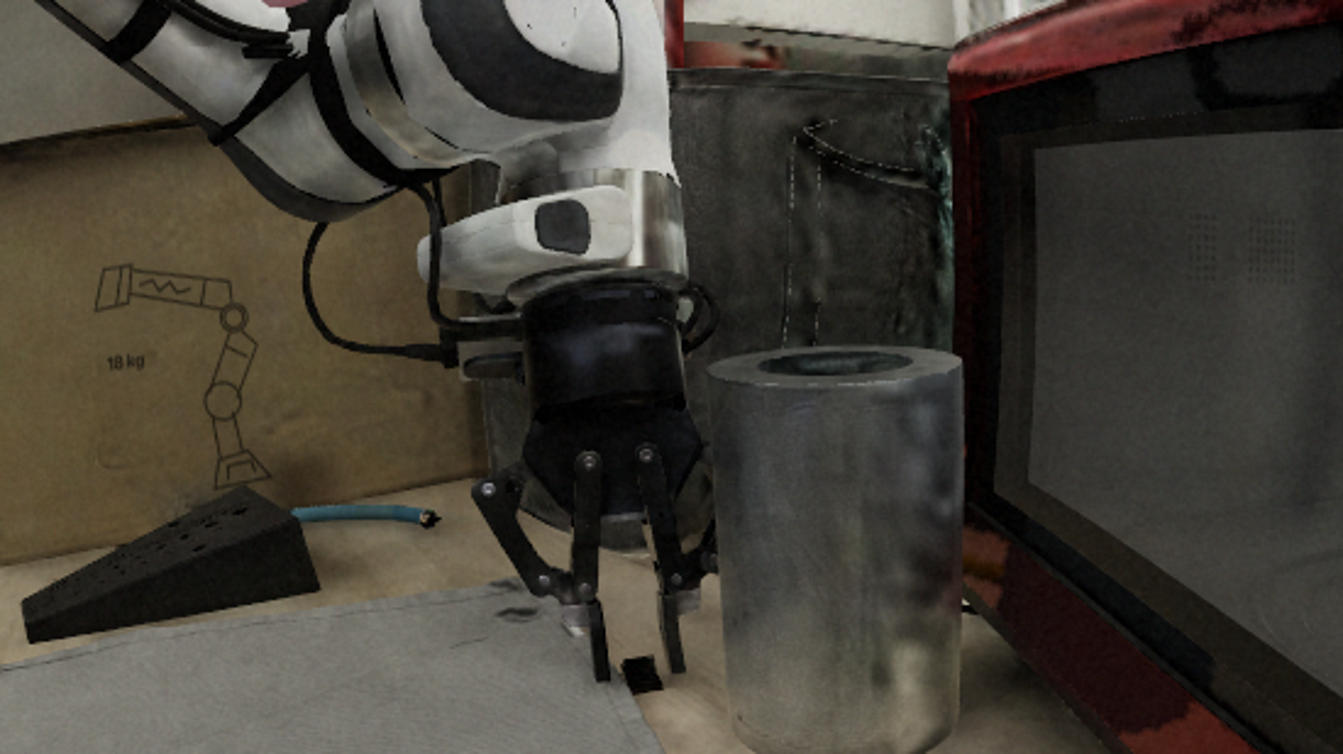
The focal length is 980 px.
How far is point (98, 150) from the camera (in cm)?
61.7
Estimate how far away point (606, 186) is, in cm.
41.1
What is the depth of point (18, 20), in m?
0.66
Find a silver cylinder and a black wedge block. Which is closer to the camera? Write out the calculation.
Silver cylinder: at (809, 621), depth ≈ 35.4 cm
Black wedge block: at (245, 567), depth ≈ 55.7 cm
Depths: 35.4 < 55.7
Closer to the camera: silver cylinder
